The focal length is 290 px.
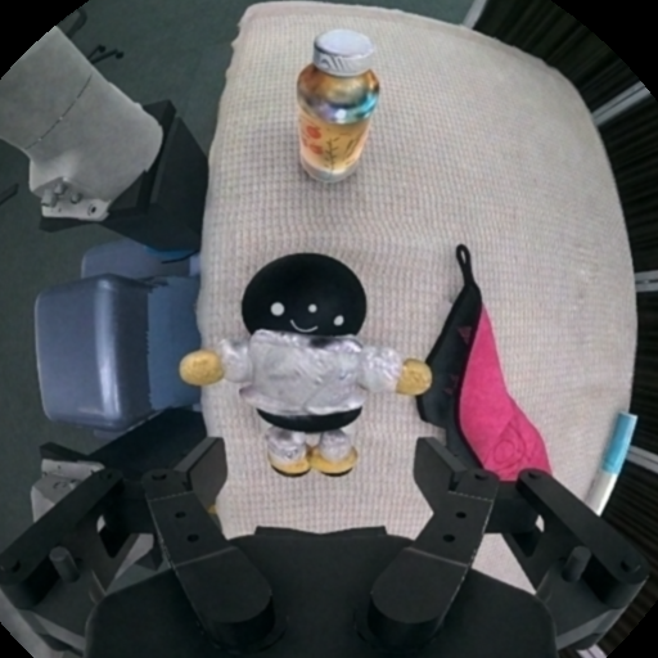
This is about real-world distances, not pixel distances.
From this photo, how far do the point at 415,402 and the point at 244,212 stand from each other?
0.281 meters

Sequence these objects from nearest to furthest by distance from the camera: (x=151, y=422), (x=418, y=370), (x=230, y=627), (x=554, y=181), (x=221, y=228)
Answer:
(x=230, y=627)
(x=418, y=370)
(x=221, y=228)
(x=554, y=181)
(x=151, y=422)

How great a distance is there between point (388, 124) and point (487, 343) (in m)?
0.289

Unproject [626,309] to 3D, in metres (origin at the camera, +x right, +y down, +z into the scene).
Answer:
(0.531, -0.050, 0.320)

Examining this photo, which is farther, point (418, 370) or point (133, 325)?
point (133, 325)

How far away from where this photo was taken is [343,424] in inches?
7.63

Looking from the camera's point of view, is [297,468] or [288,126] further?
[288,126]

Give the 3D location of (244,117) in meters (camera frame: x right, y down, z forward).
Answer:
(-0.104, -0.273, 0.292)

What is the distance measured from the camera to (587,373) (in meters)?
0.315

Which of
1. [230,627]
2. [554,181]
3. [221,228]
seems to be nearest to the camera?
[230,627]

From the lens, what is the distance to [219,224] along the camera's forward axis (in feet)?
0.954

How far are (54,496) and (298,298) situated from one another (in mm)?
392

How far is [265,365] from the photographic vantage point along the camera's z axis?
17.7 cm

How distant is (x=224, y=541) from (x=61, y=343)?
397 mm

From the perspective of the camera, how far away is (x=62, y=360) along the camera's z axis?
26.2 centimetres

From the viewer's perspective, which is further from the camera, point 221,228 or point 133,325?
point 133,325

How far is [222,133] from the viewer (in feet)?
0.953

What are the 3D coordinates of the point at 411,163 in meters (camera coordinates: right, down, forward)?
(0.100, -0.200, 0.301)

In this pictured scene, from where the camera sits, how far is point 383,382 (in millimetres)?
189

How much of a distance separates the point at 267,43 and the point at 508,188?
0.422m

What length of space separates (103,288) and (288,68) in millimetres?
386

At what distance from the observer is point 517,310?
30.7cm

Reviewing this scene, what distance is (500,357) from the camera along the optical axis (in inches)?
12.05
